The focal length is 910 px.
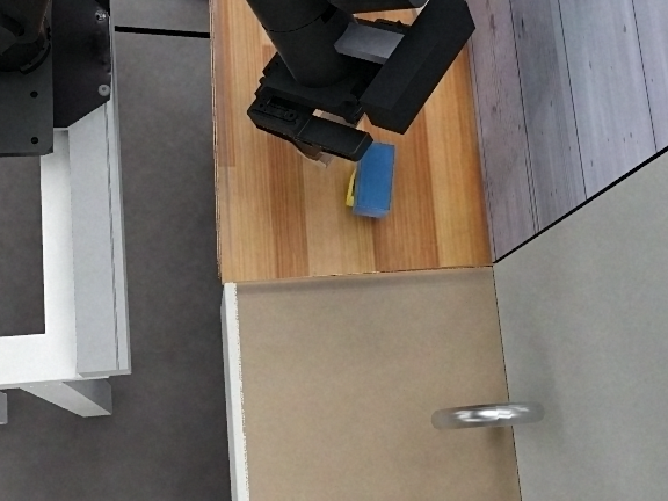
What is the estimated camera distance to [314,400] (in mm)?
773

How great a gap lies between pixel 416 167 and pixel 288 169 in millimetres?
118

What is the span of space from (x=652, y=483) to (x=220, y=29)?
532 millimetres

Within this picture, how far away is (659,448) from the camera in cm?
54.3

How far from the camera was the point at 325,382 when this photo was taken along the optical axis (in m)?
0.778

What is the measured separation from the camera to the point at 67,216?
0.798m

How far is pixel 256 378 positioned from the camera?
2.526ft

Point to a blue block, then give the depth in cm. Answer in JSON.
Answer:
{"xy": [380, 159], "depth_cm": 77.0}

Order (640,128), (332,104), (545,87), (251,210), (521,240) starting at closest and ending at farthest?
(640,128), (332,104), (545,87), (521,240), (251,210)

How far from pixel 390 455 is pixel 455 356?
10.3 cm

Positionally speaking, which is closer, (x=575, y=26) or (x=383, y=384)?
(x=575, y=26)

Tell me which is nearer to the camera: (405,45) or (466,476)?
(405,45)

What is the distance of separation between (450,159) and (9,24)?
0.396m

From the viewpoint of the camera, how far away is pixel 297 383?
2.539 feet

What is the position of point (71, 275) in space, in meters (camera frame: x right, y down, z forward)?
(-0.227, 0.022, 0.787)

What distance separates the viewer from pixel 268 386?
770 mm

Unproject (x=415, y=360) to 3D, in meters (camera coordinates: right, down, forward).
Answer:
(0.071, 0.095, 0.793)

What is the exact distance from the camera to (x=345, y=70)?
24.35 inches
